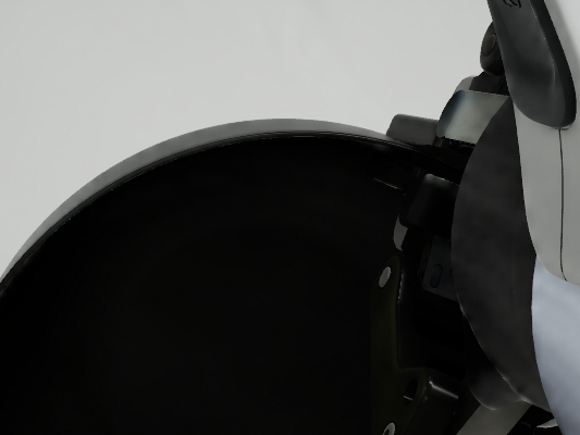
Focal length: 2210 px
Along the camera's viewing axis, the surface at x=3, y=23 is 82.2 cm out.
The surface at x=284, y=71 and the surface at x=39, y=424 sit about 33.2 cm from each other.
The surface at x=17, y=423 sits 58.2 cm from the camera.
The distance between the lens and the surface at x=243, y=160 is 57.2 cm.
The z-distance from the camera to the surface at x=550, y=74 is 33.3 cm.
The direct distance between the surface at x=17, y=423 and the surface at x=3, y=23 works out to 27.4 cm.
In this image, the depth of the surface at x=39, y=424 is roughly 58.8 cm.
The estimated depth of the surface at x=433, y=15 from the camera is 98.4 cm.
